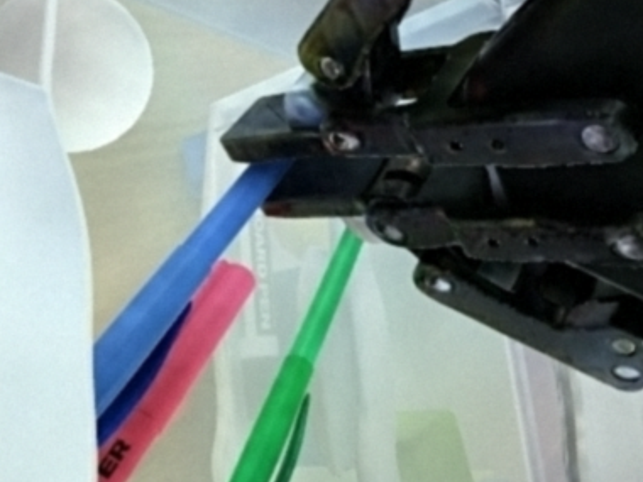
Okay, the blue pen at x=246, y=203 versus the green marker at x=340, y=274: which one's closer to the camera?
the blue pen
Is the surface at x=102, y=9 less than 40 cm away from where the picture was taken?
yep
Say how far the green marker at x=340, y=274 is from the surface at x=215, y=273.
6.2 cm
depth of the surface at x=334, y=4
13.3 cm
